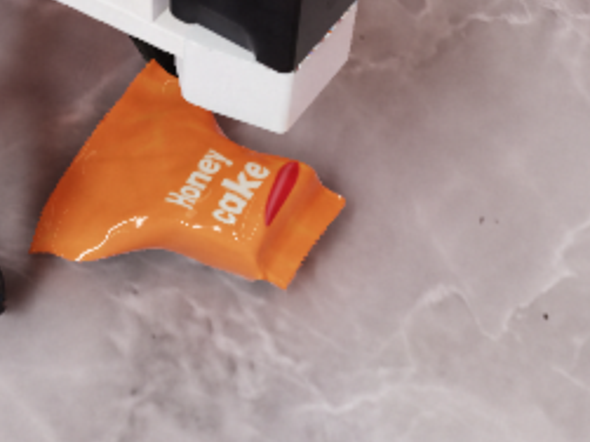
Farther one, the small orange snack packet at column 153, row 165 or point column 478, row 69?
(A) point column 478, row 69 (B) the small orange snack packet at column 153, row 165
A
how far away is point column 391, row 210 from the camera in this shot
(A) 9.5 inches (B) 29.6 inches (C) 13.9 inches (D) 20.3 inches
C
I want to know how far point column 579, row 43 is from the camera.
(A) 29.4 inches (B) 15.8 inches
B
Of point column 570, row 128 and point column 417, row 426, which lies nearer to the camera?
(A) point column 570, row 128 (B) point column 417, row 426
B
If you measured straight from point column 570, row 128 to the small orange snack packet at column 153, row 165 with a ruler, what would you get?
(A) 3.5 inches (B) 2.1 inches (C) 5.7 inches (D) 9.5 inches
C
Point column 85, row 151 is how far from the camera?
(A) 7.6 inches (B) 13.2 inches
B
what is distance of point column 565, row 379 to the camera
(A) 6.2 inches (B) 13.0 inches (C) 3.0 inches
B
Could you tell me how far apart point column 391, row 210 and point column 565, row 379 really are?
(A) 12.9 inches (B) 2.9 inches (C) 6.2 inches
B
